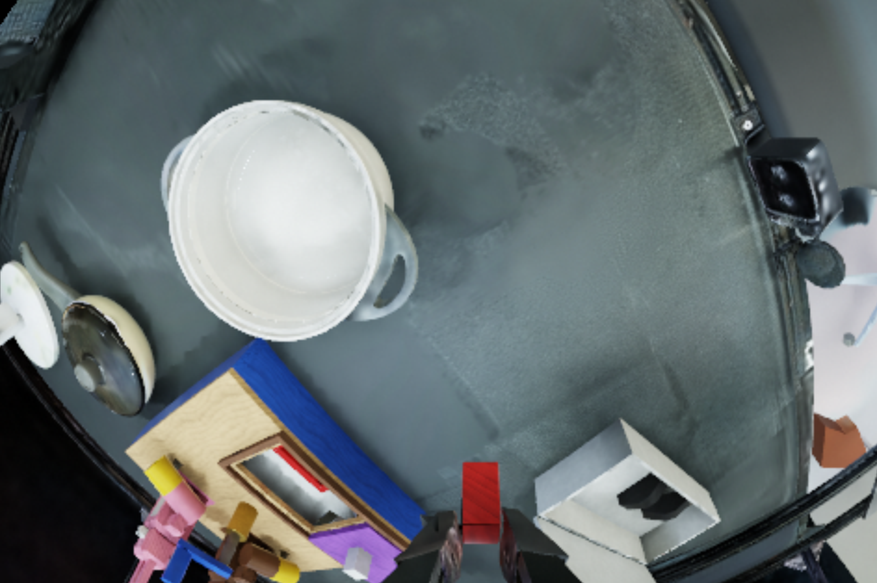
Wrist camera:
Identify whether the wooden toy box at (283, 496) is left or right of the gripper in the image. Left
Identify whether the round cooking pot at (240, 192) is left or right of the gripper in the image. Left
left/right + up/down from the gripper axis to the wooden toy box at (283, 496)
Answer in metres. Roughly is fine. Left 0.18 meters and down 0.12 meters
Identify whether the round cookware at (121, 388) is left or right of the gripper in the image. Left
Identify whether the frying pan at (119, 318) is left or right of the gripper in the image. Left
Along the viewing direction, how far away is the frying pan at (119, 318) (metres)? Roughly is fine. About 0.22 meters
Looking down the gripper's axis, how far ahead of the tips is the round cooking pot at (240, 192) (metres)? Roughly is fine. About 0.09 meters
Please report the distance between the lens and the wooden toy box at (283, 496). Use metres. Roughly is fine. About 0.32 meters
